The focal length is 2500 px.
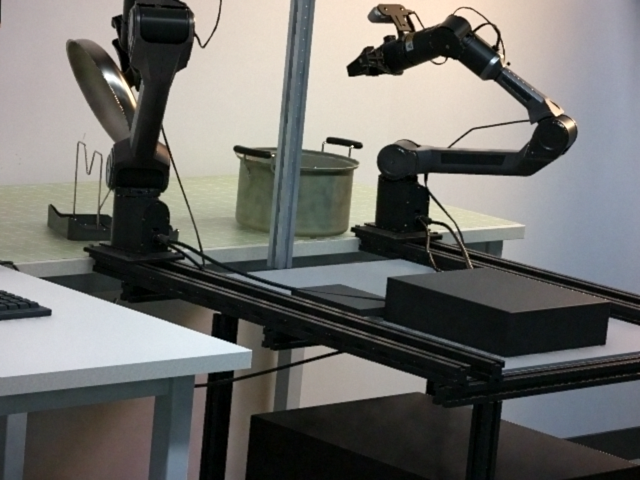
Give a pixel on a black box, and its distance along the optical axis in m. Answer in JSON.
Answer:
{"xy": [536, 310], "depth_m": 3.681}

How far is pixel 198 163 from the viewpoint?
496.3cm

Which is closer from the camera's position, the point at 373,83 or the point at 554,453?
the point at 554,453

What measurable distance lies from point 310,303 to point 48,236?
0.592 meters

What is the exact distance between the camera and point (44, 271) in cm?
397.6

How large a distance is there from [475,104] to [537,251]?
426 mm

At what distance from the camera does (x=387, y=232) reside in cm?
442.1

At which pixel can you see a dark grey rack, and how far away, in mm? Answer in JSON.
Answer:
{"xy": [74, 229], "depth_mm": 4156}

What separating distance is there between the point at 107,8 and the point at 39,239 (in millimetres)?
733

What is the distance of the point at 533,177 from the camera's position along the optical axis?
5642 mm

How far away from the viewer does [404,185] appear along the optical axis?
14.428 feet

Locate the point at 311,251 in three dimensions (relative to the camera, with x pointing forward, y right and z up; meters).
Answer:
(4.372, -0.015, -0.020)

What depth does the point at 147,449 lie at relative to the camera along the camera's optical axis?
5015 mm

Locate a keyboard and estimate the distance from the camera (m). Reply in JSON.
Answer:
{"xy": [24, 306], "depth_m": 3.584}

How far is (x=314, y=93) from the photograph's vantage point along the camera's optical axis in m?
5.139

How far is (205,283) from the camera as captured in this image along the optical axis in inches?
152.67

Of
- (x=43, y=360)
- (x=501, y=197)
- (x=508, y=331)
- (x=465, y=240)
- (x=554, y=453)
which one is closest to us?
(x=43, y=360)

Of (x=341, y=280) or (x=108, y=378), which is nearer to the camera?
(x=108, y=378)

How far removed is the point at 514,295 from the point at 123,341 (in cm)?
63.7

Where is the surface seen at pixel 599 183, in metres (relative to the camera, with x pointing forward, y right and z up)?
(5.800, 0.650, 0.131)
